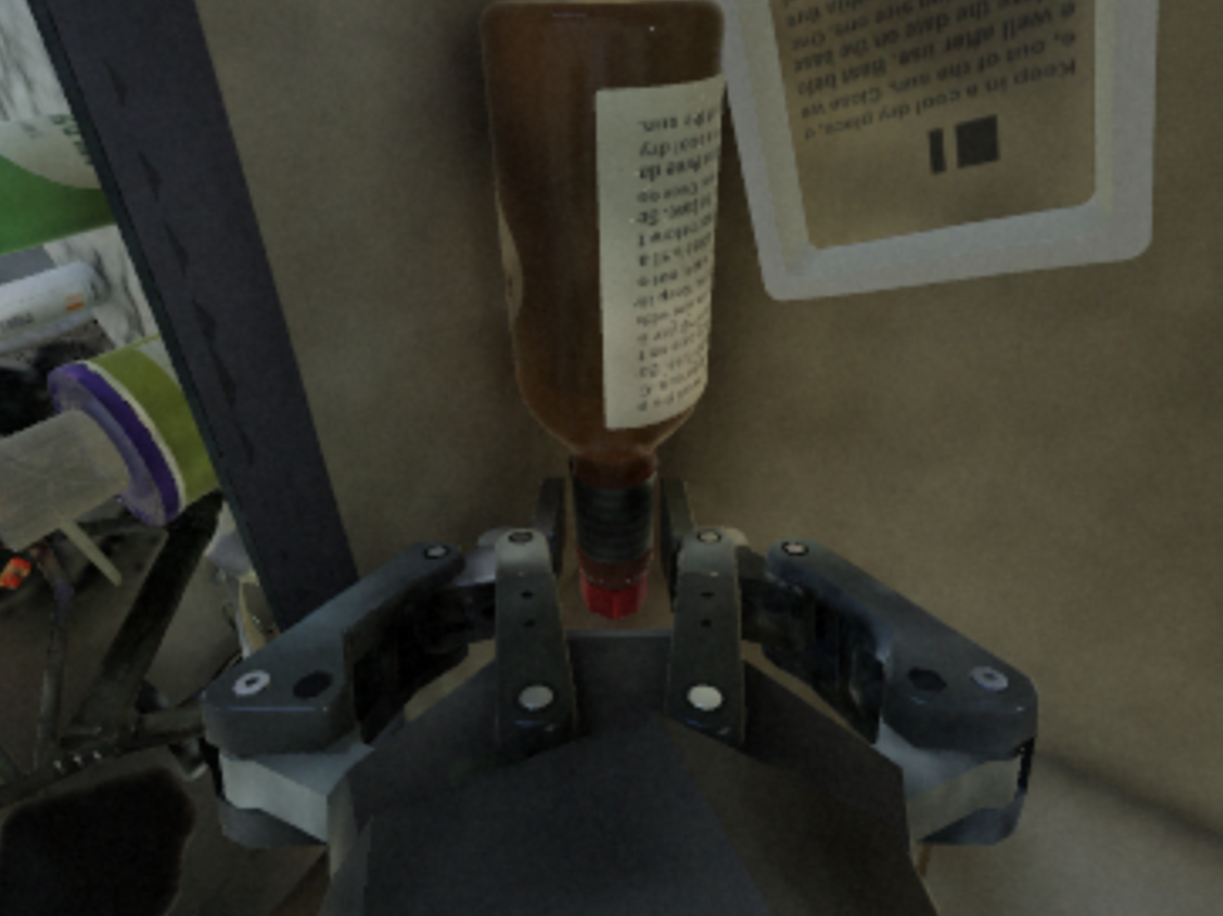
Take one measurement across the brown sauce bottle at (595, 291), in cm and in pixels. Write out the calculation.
Real span: about 4.8 cm
Edges: (506, 291), (710, 291)
Apparent span = 710 - 506 = 204 px
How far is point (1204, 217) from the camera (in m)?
0.126
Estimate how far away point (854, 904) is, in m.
0.063
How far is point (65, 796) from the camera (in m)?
1.319
